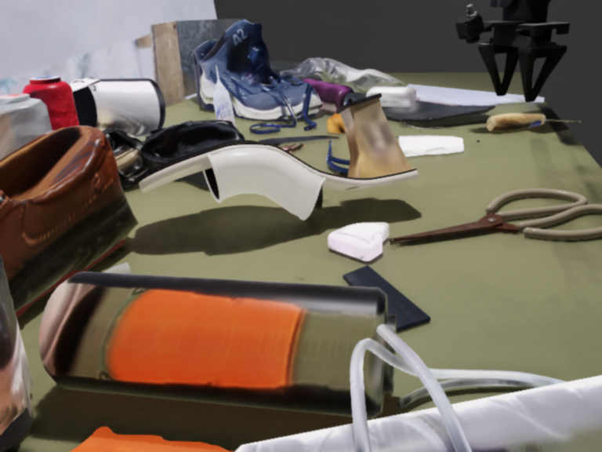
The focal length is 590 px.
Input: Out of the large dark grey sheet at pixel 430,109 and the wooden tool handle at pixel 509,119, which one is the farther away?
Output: The large dark grey sheet lies farther out.
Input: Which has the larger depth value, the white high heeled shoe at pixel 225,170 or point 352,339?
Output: It's the white high heeled shoe at pixel 225,170.
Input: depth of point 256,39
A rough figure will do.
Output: Depth: 97 cm.
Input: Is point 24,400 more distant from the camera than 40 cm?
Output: no
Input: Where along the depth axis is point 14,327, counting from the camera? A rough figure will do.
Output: Roughly 28 cm from the viewpoint.
